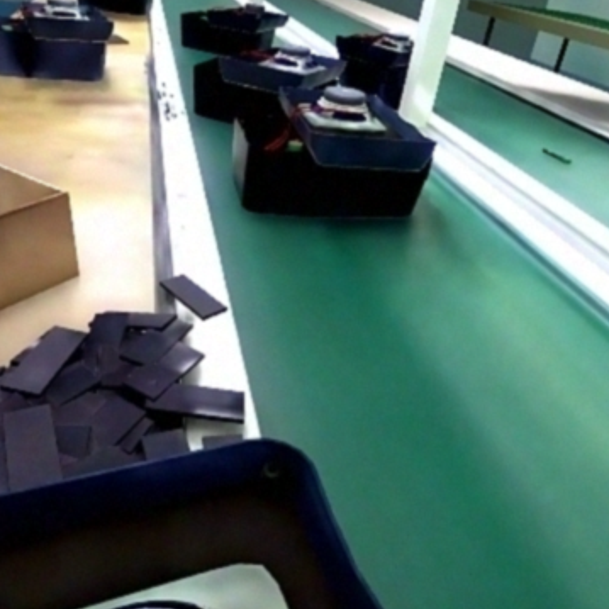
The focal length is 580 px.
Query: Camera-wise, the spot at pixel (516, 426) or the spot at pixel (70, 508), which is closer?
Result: the spot at pixel (70, 508)
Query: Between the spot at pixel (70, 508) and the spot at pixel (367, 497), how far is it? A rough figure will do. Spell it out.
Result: eight inches
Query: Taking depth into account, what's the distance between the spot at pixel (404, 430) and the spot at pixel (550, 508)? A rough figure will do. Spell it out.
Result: four inches
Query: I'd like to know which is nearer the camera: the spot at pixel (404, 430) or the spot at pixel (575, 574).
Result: the spot at pixel (575, 574)
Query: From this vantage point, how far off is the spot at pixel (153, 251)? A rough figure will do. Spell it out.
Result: twenty-two inches
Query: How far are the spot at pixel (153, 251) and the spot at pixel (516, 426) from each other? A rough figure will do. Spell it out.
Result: fourteen inches
